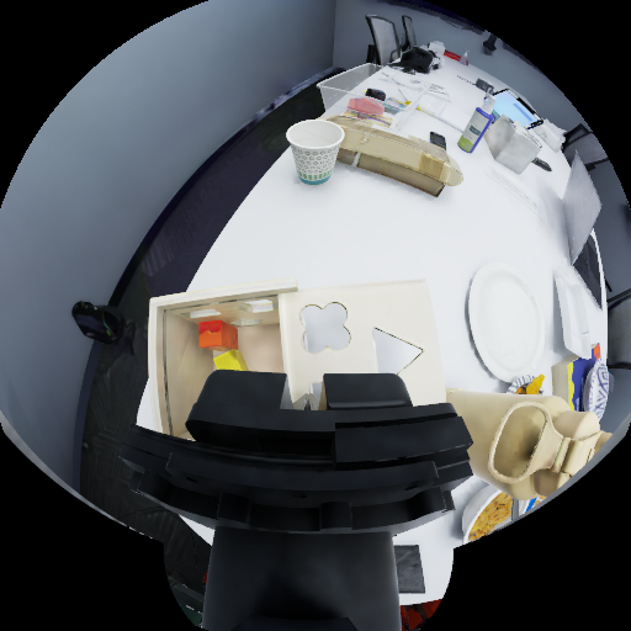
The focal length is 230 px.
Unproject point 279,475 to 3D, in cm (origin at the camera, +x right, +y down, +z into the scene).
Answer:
(-0.6, 2.6, 3.0)

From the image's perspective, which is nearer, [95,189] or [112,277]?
[95,189]

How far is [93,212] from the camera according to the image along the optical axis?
668mm

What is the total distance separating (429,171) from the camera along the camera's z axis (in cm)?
30.4

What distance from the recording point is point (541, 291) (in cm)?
32.5

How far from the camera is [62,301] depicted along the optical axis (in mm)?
654

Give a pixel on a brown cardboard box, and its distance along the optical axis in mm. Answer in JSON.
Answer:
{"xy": [366, 142], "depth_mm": 310}

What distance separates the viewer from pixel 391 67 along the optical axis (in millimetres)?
573

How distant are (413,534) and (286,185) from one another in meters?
0.652

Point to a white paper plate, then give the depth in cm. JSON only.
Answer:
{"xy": [500, 316], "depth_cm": 31.2}

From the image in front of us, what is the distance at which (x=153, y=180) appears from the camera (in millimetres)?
945

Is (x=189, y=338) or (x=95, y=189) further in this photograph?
(x=95, y=189)

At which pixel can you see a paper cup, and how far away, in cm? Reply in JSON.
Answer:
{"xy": [313, 154], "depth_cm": 27.8}

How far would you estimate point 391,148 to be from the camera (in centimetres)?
30.4

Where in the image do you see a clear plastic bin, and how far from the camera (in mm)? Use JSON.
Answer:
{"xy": [366, 109], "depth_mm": 327}

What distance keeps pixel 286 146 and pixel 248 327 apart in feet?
5.418

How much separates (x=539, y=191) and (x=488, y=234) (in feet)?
1.447

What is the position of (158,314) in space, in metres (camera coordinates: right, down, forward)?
(-0.141, -0.001, 0.173)

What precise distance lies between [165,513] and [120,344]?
1.087 meters

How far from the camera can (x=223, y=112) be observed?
108.2cm

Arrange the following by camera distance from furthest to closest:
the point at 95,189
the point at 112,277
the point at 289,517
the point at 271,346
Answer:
the point at 112,277 > the point at 95,189 > the point at 271,346 > the point at 289,517
